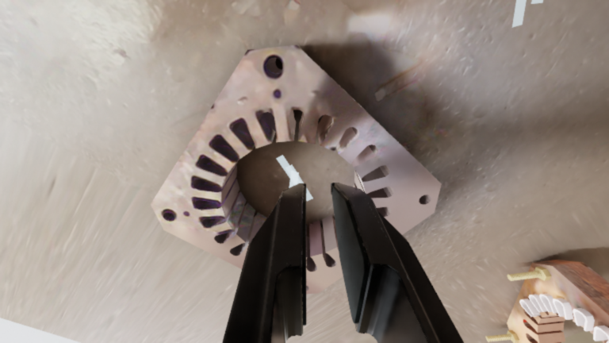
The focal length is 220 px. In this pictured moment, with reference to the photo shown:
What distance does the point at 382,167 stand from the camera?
12.4cm

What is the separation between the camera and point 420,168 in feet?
0.375

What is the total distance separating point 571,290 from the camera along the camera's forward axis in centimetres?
16.6

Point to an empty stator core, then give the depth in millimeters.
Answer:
(249,114), 101 millimeters

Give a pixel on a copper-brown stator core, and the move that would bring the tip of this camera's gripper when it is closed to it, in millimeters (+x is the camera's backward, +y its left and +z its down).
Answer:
(543, 297), offset (-88, -198, 100)

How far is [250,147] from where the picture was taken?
0.111 m

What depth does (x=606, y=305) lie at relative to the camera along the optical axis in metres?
0.149

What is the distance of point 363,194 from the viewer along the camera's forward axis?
0.241ft

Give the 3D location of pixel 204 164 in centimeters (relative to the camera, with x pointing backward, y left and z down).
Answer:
(-11.7, 5.3, -0.4)

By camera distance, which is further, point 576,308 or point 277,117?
point 576,308

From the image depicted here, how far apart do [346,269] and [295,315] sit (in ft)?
0.070

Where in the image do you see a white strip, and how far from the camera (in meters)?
[521, 9], 0.106 meters

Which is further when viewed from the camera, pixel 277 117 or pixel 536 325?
pixel 536 325

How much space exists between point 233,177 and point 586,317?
0.866 feet

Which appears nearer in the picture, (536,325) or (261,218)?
(261,218)

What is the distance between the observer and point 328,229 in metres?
0.159

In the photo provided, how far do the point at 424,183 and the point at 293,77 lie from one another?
87 millimetres

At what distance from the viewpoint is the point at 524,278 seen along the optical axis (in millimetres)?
185

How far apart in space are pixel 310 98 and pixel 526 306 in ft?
0.934

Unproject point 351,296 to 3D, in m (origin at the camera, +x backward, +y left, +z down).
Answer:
(-0.064, -0.014, 0.036)
